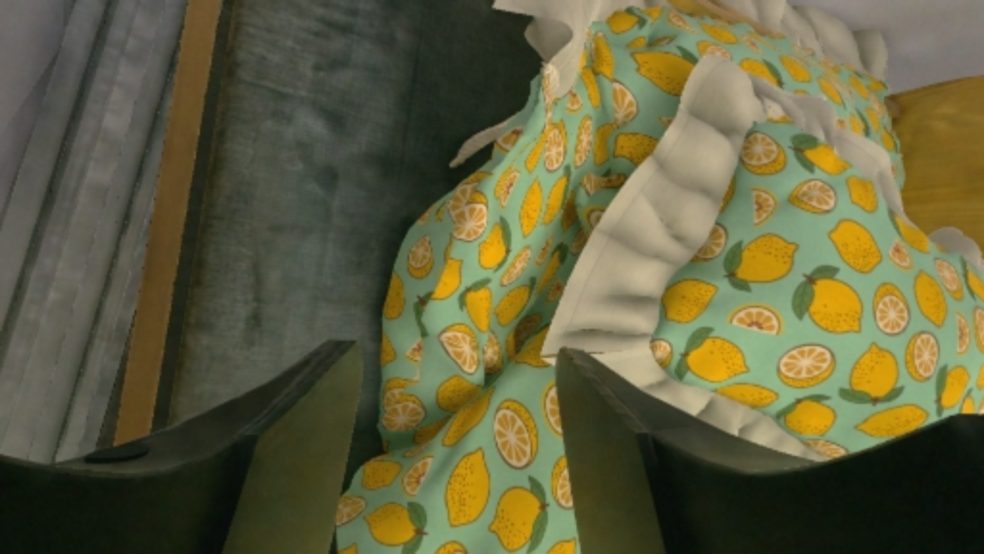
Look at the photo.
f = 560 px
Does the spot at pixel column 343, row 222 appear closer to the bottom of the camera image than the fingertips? no
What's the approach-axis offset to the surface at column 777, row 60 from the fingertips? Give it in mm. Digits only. 217
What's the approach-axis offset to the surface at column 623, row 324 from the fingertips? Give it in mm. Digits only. 59
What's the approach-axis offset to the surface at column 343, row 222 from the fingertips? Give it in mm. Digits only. 103
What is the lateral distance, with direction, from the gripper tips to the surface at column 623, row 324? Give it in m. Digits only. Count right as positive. 0.064
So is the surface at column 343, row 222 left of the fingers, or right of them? left
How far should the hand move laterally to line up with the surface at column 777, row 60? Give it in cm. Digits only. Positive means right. 17.1
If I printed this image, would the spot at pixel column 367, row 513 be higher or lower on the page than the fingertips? lower
